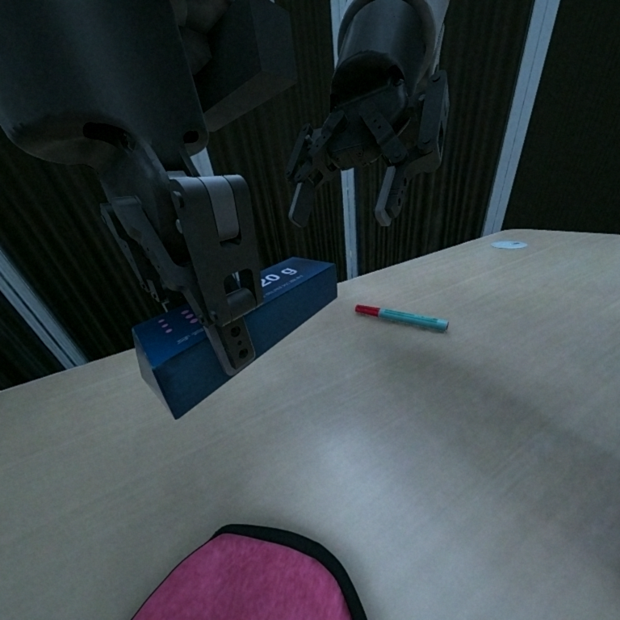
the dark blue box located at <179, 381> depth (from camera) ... 4.6 in
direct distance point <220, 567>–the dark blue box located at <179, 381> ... 4.5 in
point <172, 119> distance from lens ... 3.4 in
